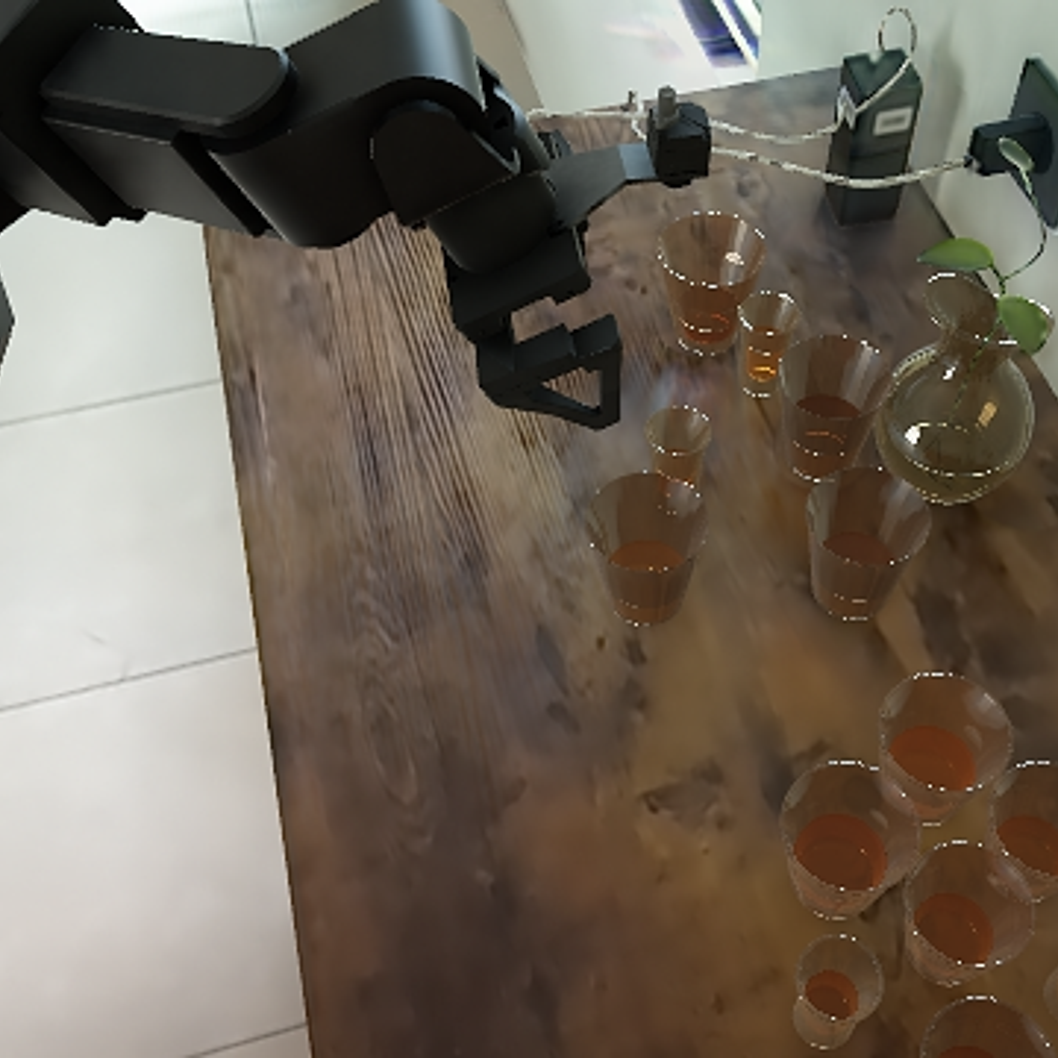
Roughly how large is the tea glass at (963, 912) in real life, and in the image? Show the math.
Real span ≈ 6.7 cm
Edges: (931, 848), (992, 969)
Span in the image = √((992 − 931)² + (969 − 848)²) = 136 px
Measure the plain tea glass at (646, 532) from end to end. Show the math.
Real span ≈ 9.9 cm
Edges: (646, 473), (646, 625)
Span in the image = 625 − 473 = 152 px
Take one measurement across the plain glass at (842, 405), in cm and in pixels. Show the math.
Real span ≈ 7.4 cm
Edges: (781, 412), (884, 401)
Span in the image = √((884 − 781)² + (412 − 401)²) = 104 px
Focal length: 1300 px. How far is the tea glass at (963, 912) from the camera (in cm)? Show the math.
Distance from the camera = focal length × real span ÷ span in the image = 1300 × 6.7 ÷ 136 = 64.0 cm
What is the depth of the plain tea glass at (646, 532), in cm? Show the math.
Distance from the camera = focal length × real span ÷ span in the image = 1300 × 9.9 ÷ 152 = 84.7 cm
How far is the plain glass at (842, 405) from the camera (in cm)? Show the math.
Distance from the camera = focal length × real span ÷ span in the image = 1300 × 7.4 ÷ 104 = 92.5 cm
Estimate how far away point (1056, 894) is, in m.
0.751
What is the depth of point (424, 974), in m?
0.723
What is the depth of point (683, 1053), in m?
0.698
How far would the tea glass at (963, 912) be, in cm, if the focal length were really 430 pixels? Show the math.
Distance from the camera = focal length × real span ÷ span in the image = 430 × 6.7 ÷ 136 = 21.2 cm
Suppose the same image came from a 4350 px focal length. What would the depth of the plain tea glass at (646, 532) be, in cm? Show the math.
Distance from the camera = focal length × real span ÷ span in the image = 4350 × 9.9 ÷ 152 = 283.3 cm
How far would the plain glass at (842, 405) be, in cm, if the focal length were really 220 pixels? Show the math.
Distance from the camera = focal length × real span ÷ span in the image = 220 × 7.4 ÷ 104 = 15.7 cm
